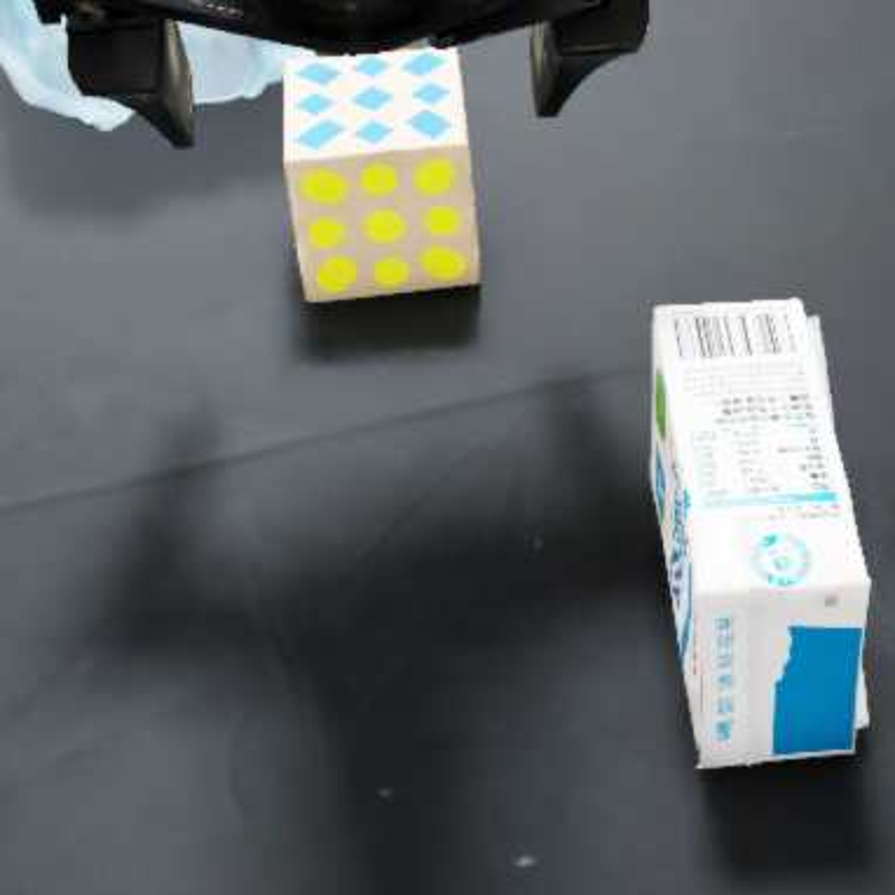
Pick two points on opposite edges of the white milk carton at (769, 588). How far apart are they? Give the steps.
Physical size ~ 12.2 cm
Endpoints: (724, 302), (797, 758)
Apparent size = sqrt((797 - 724)**2 + (758 - 302)**2) = 462 px
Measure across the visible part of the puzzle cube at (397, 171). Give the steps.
Physical size ~ 5.6 cm
Endpoints: (288, 182), (470, 164)
Apparent size = sqrt((470 - 288)**2 + (182 - 164)**2) = 183 px
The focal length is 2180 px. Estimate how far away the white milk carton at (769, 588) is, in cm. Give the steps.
Distance = focal length * physical size / apparent size = 2180 * 12.2 / 462 = 57.6 cm
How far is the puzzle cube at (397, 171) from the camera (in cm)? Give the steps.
Distance = focal length * physical size / apparent size = 2180 * 5.6 / 183 = 66.7 cm
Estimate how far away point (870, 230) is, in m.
0.71
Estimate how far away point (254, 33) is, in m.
0.55
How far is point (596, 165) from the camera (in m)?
0.74
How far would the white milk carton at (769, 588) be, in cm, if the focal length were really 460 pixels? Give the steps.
Distance = focal length * physical size / apparent size = 460 * 12.2 / 462 = 12.1 cm
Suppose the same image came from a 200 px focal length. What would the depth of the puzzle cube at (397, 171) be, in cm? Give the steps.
Distance = focal length * physical size / apparent size = 200 * 5.6 / 183 = 6.1 cm
